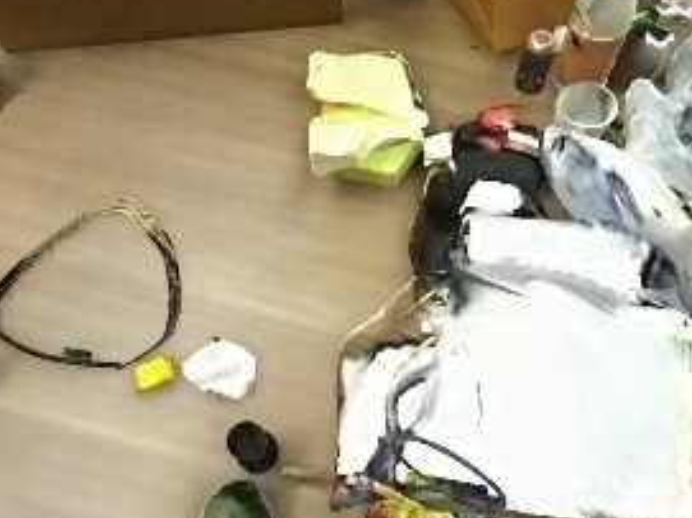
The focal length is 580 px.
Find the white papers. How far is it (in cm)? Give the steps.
Position in the image: (555, 399)
Opposite edges: (514, 510), (588, 276)
Apparent size = sqrt((588 - 514)^2 + (510 - 276)^2) = 245 px
True size: about 24.6 cm
Distance = focal length * true size / apparent size = 580 * 24.6 / 245 = 58.2 cm
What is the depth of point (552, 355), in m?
0.588
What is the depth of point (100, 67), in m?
0.795
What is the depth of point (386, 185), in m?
0.721
